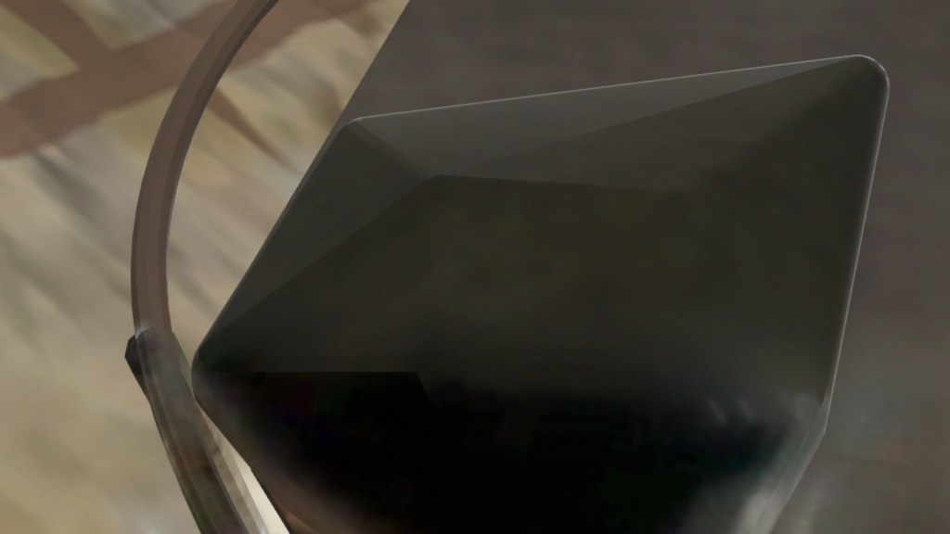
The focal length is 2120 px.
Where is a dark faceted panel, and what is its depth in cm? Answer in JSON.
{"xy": [640, 371], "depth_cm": 60.4}
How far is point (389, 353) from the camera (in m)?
0.594
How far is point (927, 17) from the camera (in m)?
0.850
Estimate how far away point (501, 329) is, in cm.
59.5
